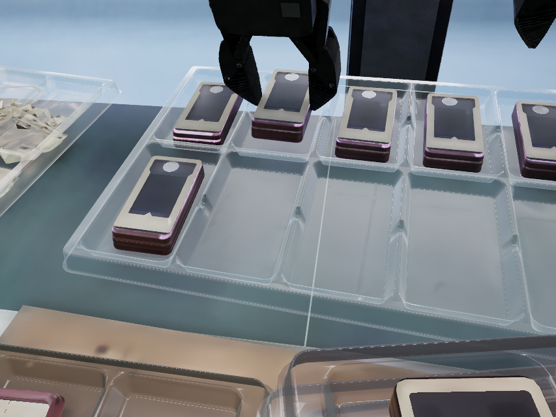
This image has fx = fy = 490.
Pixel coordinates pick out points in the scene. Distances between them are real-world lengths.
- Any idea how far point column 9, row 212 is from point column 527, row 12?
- 462 millimetres
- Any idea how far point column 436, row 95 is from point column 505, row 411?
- 413 millimetres
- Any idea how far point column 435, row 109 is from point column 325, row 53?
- 157 millimetres
